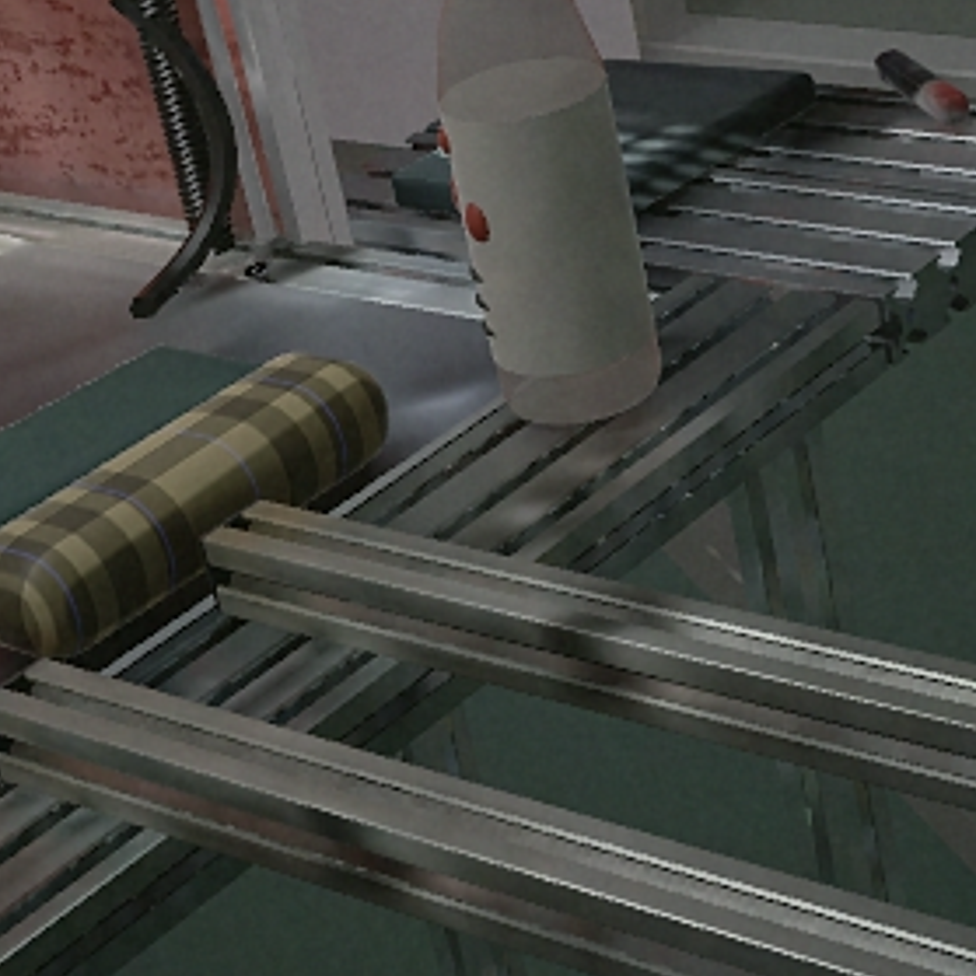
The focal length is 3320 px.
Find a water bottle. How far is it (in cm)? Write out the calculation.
Location: (533, 285)
Opposite edges: (451, 170), (619, 136)
Size in pixels = √((619 − 451)² + (170 − 136)²) = 171 px
Real size ≈ 6.1 cm
Depth = focal length × real size / size in pixels = 3320 × 6.1 / 171 = 118.4 cm
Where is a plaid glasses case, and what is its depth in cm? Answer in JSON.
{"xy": [85, 592], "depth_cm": 109.5}
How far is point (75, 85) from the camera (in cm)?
148.5
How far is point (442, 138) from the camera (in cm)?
117.7
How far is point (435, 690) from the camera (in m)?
1.095
